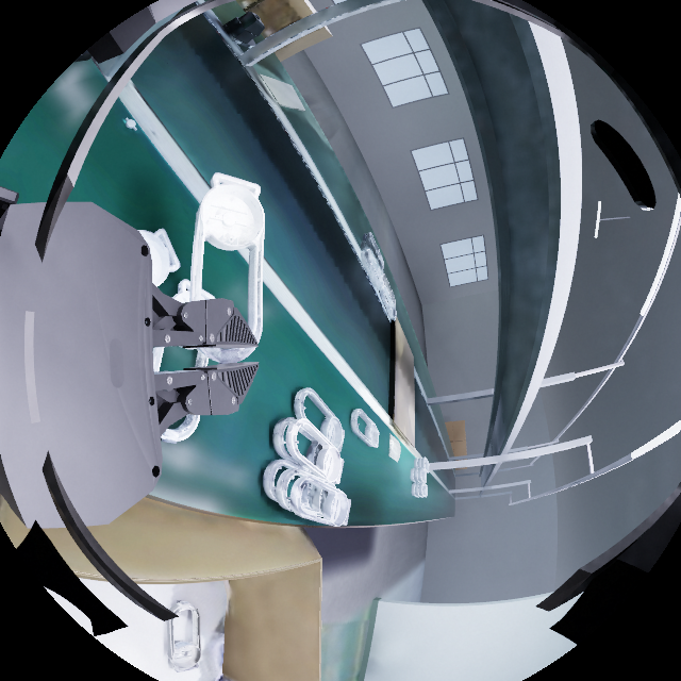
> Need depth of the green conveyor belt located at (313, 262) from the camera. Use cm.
57.4
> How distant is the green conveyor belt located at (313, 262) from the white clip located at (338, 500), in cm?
48.8
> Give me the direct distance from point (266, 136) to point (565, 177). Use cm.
58.2
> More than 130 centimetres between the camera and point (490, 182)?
No.
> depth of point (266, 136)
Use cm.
46.2
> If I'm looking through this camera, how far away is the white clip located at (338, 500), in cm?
41.0
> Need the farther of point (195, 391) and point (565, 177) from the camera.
point (565, 177)
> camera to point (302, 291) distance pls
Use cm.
51.2
